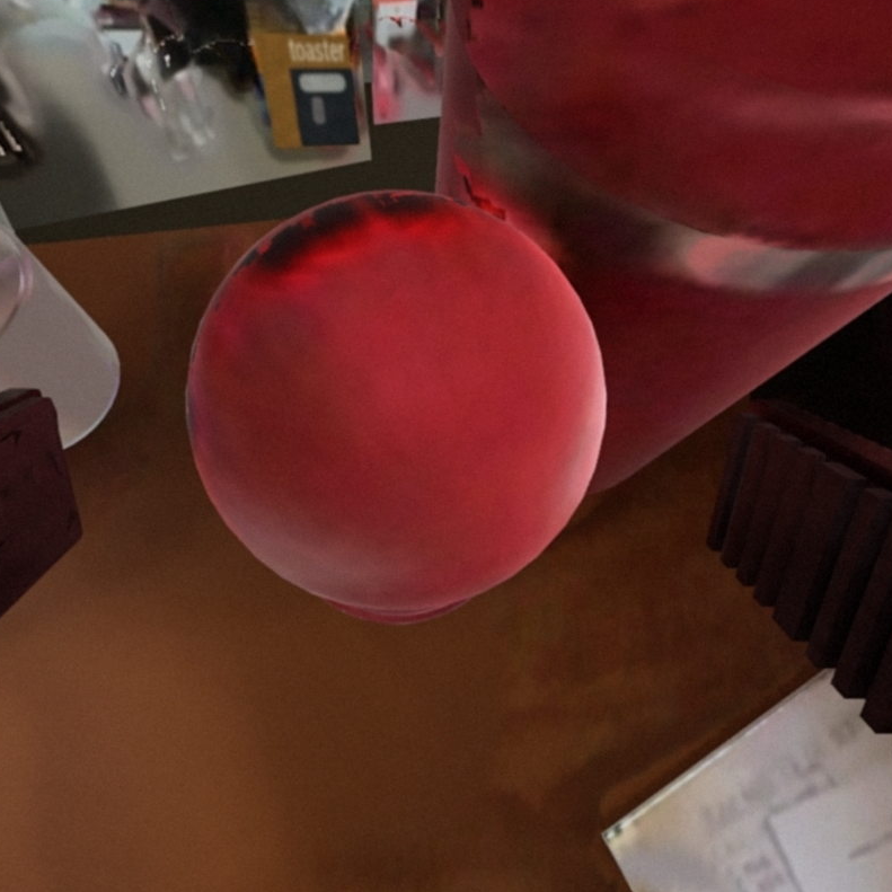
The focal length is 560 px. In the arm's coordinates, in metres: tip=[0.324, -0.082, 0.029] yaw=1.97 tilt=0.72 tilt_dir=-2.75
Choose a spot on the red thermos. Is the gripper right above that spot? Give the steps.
Red thermos: pixel (690, 306)
Going straight down, the gripper lands at: (399, 530)
Gap right in the image: about 0.057 m
Gap up in the image: about 0.040 m
Image right, in the arm's axes = (cos(yaw), sin(yaw)) = (cos(1.97), sin(1.97)) = (-0.389, 0.921)
Image up, in the arm's axes = (-sin(yaw), cos(yaw)) = (-0.921, -0.389)
Move = gap right * image right + gap up * image up = 0.057 * (-0.389, 0.921) + 0.040 * (-0.921, -0.389) = (-0.059, 0.037) m
Goal = tip + move = (0.324, -0.082) + (-0.059, 0.037) = (0.265, -0.045) m
Distance to move = sqrt((-0.059)^2 + 0.037^2) = 0.070 m
Lined up (within 0.02 m)? 0.070 >= 0.02, so no
